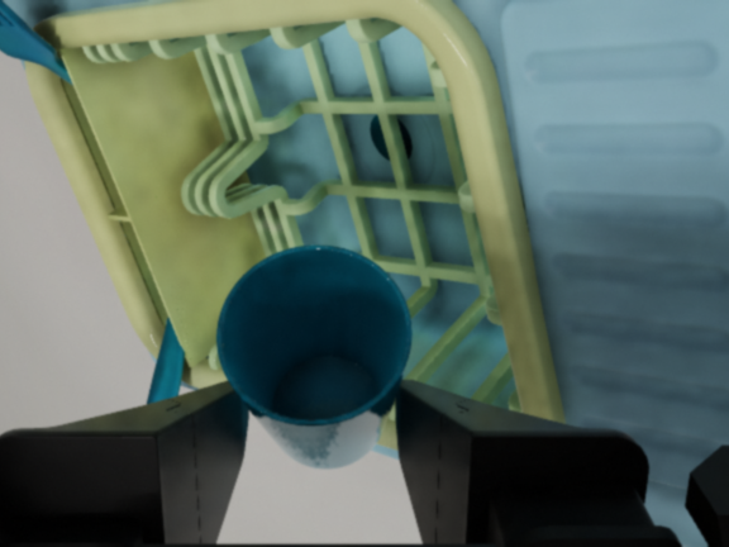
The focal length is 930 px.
What depth would a depth sensor at the camera report for the yellow green dish rack at pixel [167, 67]? Roughly is fine. Answer: 31 cm.
Check whether the spot at pixel [604, 496] lies at a greater depth than the spot at pixel [101, 76]. Answer: Nope.
From this vantage point, how far off is the spot at pixel [42, 14]? Roughly is fine. Answer: 29 cm.
What depth would a depth sensor at the camera report for the blue toy fork at pixel [6, 28]? Roughly is fine. Answer: 28 cm.
Is the spot at pixel [538, 250] nearer the camera than the spot at pixel [635, 137], or is it the reverse? Answer: The spot at pixel [635, 137].
